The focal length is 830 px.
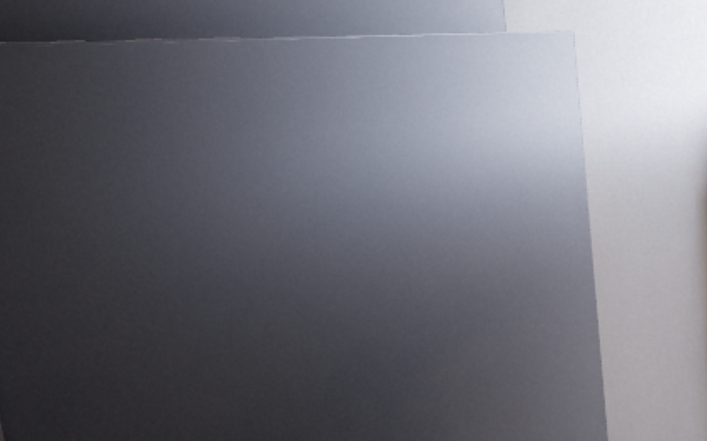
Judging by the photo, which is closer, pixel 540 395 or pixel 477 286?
pixel 477 286

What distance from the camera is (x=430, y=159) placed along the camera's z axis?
0.129 meters

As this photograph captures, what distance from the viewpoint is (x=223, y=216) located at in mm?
84

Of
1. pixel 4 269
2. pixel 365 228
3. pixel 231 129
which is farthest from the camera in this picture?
pixel 365 228

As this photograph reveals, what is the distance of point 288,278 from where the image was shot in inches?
3.70

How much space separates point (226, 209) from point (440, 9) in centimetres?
10.8

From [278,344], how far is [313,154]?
23mm

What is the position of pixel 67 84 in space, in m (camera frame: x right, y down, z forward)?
(-0.023, -0.011, 0.067)

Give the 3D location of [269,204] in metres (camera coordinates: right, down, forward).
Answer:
(-0.009, -0.002, 0.091)

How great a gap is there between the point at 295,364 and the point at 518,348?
0.079 m

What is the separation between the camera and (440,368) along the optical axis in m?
0.130

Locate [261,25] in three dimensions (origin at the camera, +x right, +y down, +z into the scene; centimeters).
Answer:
(-1.3, -2.8, 12.1)

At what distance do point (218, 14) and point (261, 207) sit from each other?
0.036 metres

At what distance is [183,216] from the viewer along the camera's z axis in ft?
0.259

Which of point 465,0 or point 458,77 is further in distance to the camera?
point 465,0

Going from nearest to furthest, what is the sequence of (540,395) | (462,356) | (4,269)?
1. (4,269)
2. (462,356)
3. (540,395)

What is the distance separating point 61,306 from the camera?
0.066 meters

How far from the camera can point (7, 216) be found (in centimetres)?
6.2

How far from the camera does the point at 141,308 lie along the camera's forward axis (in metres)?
0.074

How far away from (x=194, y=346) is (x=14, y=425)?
21 millimetres

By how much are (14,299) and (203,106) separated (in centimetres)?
2.9

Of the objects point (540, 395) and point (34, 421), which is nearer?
point (34, 421)

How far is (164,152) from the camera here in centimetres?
7.7
